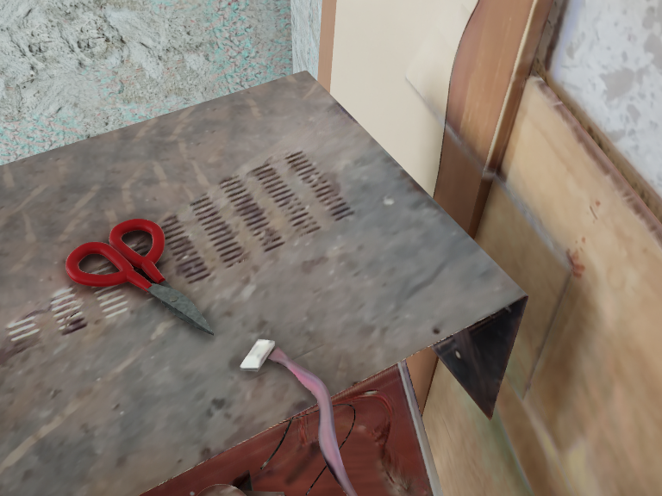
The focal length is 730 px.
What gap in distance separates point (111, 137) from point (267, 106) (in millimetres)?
126

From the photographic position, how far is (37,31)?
1.618 meters

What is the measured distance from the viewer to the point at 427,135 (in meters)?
0.709

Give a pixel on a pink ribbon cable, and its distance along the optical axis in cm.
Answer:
(328, 431), 37.3 cm

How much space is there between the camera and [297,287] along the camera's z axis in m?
0.447

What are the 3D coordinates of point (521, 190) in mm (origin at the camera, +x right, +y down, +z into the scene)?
(146, -44, 565)

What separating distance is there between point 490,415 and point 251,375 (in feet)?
0.702

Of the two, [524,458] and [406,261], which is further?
[524,458]

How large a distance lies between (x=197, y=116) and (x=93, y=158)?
0.090 metres

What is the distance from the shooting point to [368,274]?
1.495ft

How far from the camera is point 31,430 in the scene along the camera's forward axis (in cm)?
37.2

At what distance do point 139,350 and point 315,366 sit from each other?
9.9cm

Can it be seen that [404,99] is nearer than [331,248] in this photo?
No

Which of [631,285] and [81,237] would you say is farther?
[81,237]

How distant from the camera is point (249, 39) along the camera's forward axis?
5.728ft

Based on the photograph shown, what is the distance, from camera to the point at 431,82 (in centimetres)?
68.2

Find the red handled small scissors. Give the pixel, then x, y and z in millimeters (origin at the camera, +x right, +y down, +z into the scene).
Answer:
[191, 315], at (-80, 39, 423)

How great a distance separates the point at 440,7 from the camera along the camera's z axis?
64.1 centimetres

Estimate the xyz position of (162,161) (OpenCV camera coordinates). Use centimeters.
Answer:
(-12.5, -6.4, 54.1)
